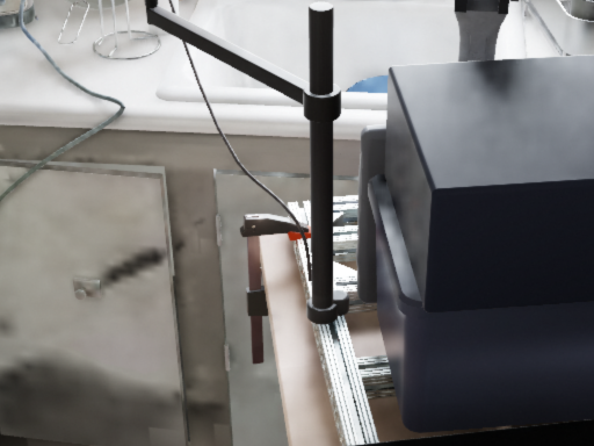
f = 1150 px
How far away from the viewer does the spot at pixel (396, 213) sit? Measure in m.
1.33 m, roughly.
Depth to the spot at pixel (144, 162), please. Measure in m.
1.98 m, roughly.
Please report the distance between the lens and the spot at pixel (37, 80). Measure in m.
It's roughly 2.01 m from the lens.
What's the depth of the spot at pixel (57, 228) in this frame? Measure in m.
Roughly 2.05 m.
From the camera, how far is the spot at pixel (125, 313)? Measure in m.
2.13 m.
